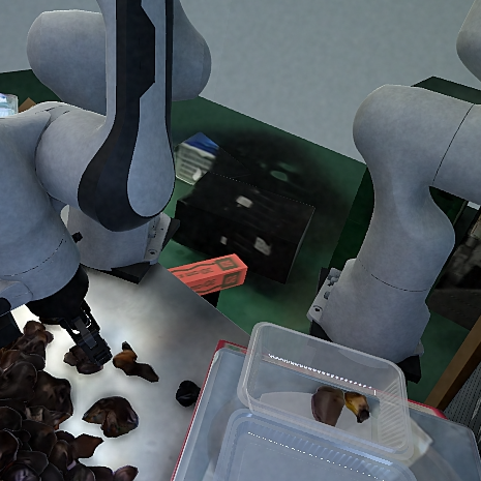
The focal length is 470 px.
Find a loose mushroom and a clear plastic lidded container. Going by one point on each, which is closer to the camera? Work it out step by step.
Loose mushroom: at (130, 364), depth: about 63.8 cm
Clear plastic lidded container: at (289, 461), depth: about 43.1 cm
Compare the depths: 43.1 < 63.8
Answer: clear plastic lidded container
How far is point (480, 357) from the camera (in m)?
1.146
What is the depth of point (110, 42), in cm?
38.6
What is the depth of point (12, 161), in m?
0.405
